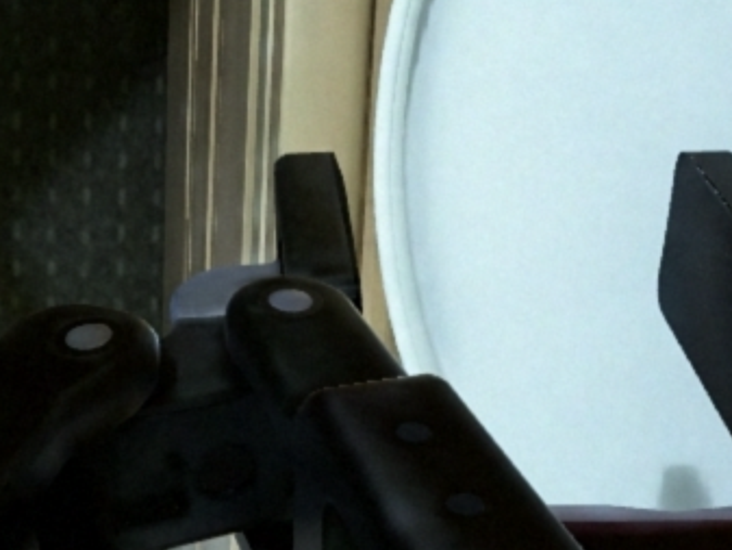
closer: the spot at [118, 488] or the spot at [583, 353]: spot at [118, 488]
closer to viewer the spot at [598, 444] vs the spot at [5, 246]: spot at [598, 444]
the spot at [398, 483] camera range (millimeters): 94
